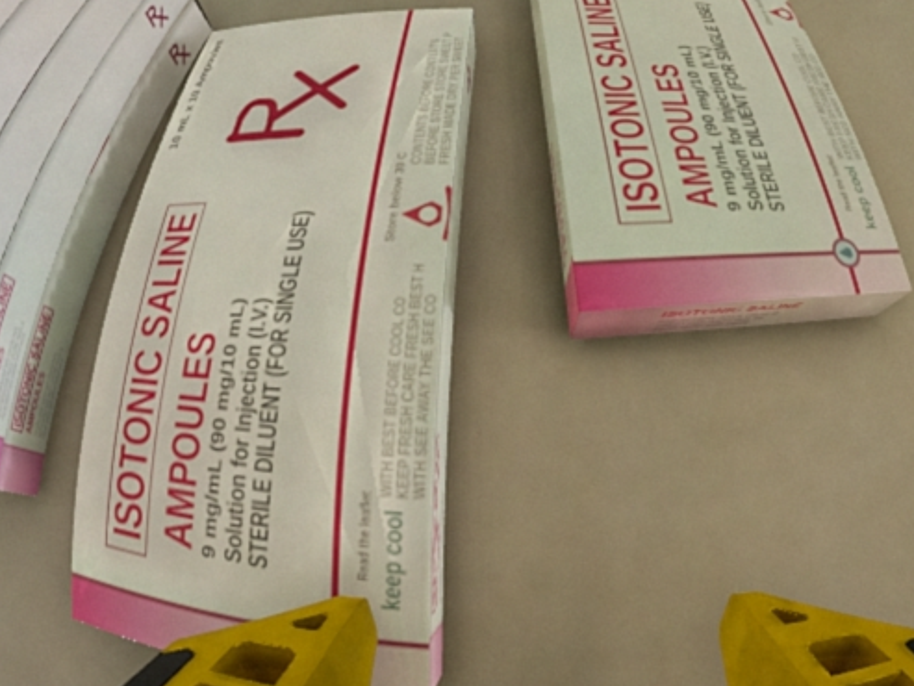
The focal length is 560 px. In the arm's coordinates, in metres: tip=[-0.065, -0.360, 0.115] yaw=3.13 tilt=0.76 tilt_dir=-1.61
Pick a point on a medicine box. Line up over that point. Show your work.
Medicine box: at (705, 49)
Going straight down, the gripper lands at: (538, 587)
Offset right in the picture ≈ 0.062 m
Offset up in the picture ≈ 0.179 m
Picture right, in the arm's axes = (cos(yaw), sin(yaw)) = (cos(3.13), sin(3.13)) = (-1.000, 0.012)
Picture up, in the arm's axes = (-sin(yaw), cos(yaw)) = (-0.012, -1.000)
Move = offset right * picture right + offset up * picture up = 0.062 * (-1.000, 0.012) + 0.179 * (-0.012, -1.000) = (-0.064, -0.178) m
Target = tip + move = (-0.065, -0.360) + (-0.064, -0.178) = (-0.129, -0.538) m
Distance to move = sqrt((-0.064)^2 + (-0.178)^2) = 0.189 m
Lined up to begin with (within 0.02 m)? 0.189 >= 0.02, so no
